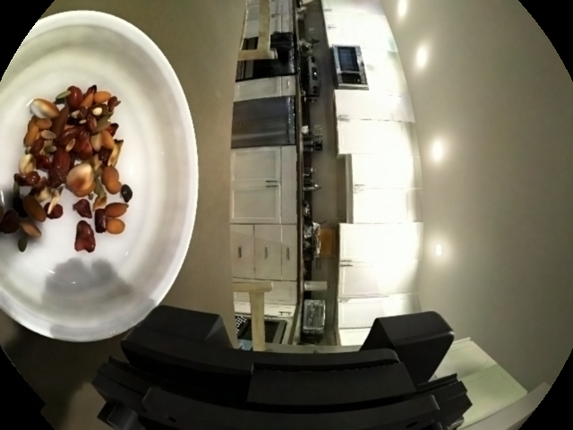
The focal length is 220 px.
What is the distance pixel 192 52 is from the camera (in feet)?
0.75

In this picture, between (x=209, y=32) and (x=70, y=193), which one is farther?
(x=209, y=32)

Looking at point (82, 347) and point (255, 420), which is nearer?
point (255, 420)

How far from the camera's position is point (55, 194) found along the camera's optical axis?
7.2 centimetres

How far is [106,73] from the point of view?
0.281 ft

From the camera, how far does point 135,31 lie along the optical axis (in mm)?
68

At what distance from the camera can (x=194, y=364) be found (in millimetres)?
31

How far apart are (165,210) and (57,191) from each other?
8.8cm

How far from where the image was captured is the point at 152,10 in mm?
128

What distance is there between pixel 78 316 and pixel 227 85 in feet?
1.39

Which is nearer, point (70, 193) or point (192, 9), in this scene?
point (70, 193)

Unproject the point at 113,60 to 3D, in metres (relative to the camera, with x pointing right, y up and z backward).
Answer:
(-0.109, 0.097, -0.081)

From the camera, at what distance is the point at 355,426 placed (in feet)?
0.06

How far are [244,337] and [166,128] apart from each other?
179.5cm

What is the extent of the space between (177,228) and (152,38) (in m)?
0.21

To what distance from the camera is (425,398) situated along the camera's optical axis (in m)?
0.02

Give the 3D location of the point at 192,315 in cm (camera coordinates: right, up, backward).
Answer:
(-2.3, -2.4, -4.5)

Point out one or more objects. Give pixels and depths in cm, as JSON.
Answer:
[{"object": "cranberry", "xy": [64, 158], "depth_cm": 7.3}, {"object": "cream-white nut", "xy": [81, 172], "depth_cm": 8.8}, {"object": "brown snack morsel", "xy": [40, 211], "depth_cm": 6.2}]
